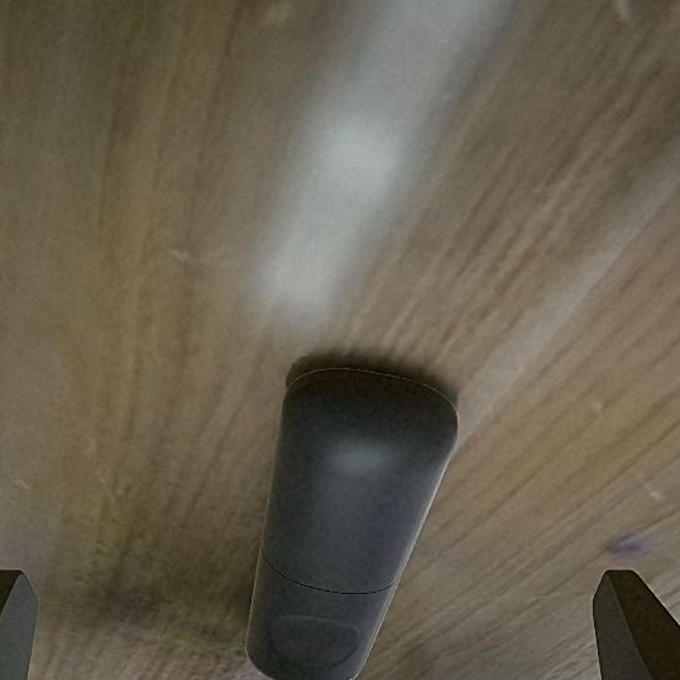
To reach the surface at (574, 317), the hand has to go right.
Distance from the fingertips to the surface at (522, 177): 8.3 centimeters.
